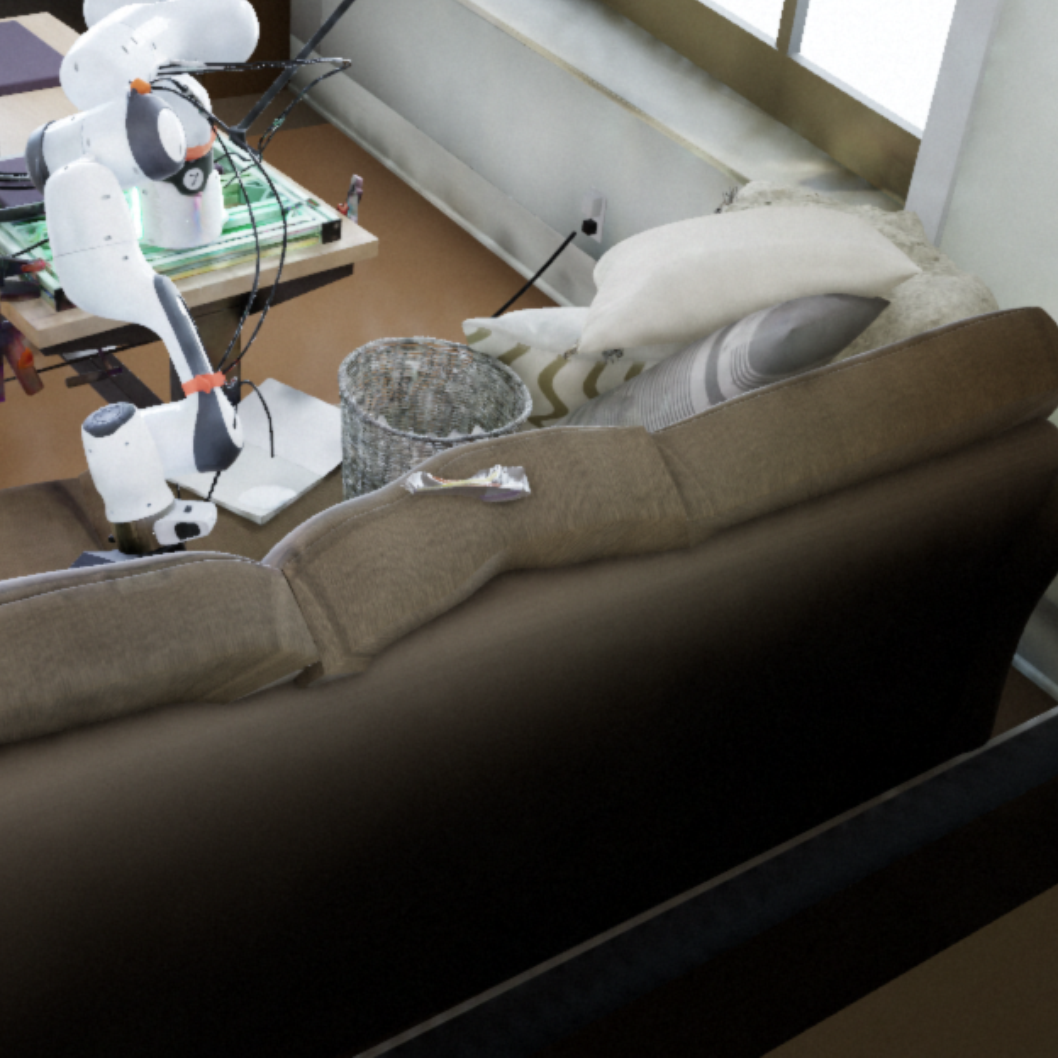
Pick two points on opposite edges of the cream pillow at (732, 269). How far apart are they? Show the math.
Real size ≈ 42.4 cm
Edges: (590, 305), (881, 233)
Apparent size = √((881 − 590)² + (305 − 233)²) = 300 px
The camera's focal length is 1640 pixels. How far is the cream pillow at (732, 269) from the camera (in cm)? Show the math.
Depth = focal length × real size / apparent size = 1640 × 42.4 / 300 = 231.8 cm
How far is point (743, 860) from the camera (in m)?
2.478
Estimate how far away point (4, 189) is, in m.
2.590
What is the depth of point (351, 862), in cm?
196.2
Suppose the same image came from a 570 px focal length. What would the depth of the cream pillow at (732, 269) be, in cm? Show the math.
Depth = focal length × real size / apparent size = 570 × 42.4 / 300 = 80.6 cm
